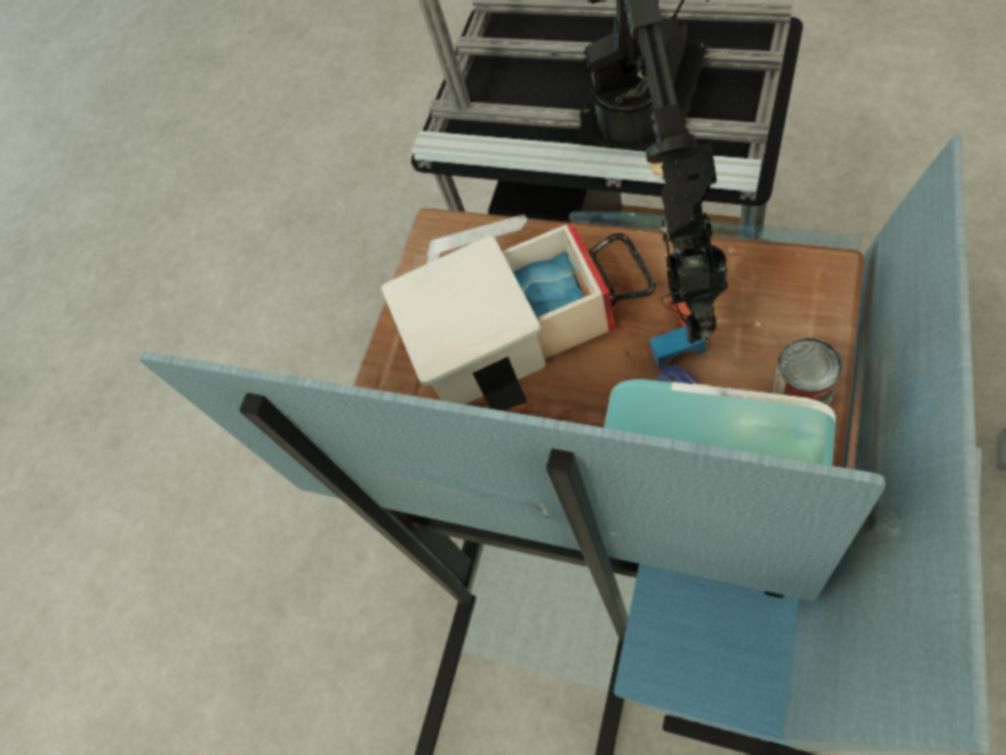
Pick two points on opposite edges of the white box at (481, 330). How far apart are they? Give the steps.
Physical span: about 15.0 cm
Opposite edges: (412, 363), (531, 308)
Apparent span = sqrt((531 - 412)^2 + (363 - 308)^2) = 131 px
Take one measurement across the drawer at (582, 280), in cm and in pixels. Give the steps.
Physical span: about 14.1 cm
Opposite edges: (560, 226), (604, 332)
Apparent span = sqrt((604 - 560)^2 + (332 - 226)^2) = 115 px
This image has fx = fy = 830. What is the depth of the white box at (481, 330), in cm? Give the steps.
Distance from the camera = focal length * physical span / apparent span = 830 * 15.0 / 131 = 95.0 cm
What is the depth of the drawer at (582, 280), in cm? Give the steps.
Distance from the camera = focal length * physical span / apparent span = 830 * 14.1 / 115 = 101.8 cm
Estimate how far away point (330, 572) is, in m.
1.68
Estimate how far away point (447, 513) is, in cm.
104.8
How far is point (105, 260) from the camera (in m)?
2.20
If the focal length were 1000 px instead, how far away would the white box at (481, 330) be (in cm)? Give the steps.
Distance from the camera = focal length * physical span / apparent span = 1000 * 15.0 / 131 = 114.5 cm
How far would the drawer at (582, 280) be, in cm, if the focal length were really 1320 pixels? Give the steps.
Distance from the camera = focal length * physical span / apparent span = 1320 * 14.1 / 115 = 161.8 cm
